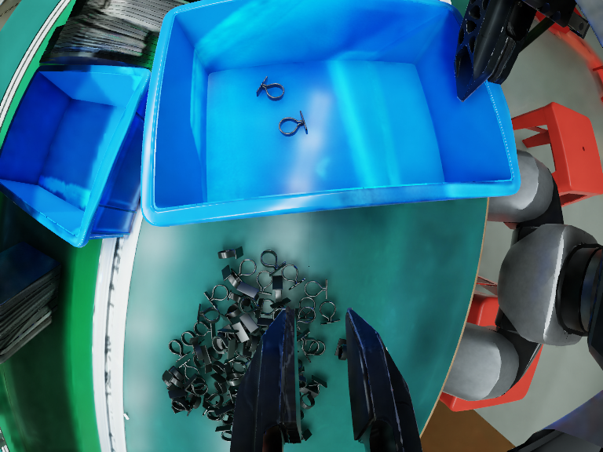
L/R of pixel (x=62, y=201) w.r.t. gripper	left
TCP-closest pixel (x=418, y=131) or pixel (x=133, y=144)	pixel (x=418, y=131)
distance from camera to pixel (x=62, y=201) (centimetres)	19.7
